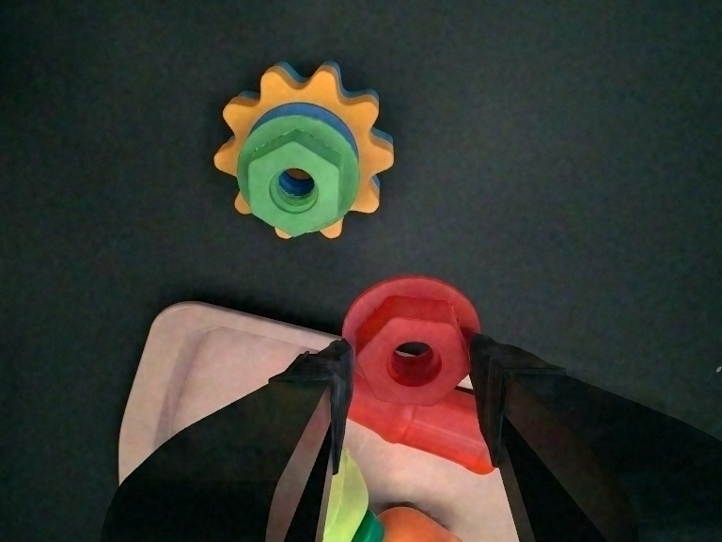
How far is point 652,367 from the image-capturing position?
0.243 meters

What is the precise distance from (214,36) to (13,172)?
0.287 feet

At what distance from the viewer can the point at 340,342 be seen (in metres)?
0.143

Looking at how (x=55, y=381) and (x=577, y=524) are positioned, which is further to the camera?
(x=55, y=381)

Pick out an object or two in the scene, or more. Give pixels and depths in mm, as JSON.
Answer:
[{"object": "green toy", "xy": [308, 211], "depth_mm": 164}, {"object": "red nut", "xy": [432, 319], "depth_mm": 138}, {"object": "yellow gear", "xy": [357, 120], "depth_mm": 178}]

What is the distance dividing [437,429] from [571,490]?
0.137 metres

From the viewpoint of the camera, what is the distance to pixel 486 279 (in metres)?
0.226

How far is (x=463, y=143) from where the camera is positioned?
201mm

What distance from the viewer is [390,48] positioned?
0.615 ft

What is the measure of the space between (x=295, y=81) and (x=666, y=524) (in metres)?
0.152

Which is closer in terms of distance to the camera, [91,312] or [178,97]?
[178,97]

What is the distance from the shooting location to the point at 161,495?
0.073m

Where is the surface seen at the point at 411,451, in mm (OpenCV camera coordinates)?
(22, 78, 265)

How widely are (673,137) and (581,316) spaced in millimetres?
72

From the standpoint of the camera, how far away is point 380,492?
278 millimetres

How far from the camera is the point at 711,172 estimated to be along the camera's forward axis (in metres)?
0.203

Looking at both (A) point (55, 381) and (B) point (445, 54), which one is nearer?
(B) point (445, 54)

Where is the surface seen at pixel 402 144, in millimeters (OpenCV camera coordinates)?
(14, -42, 202)
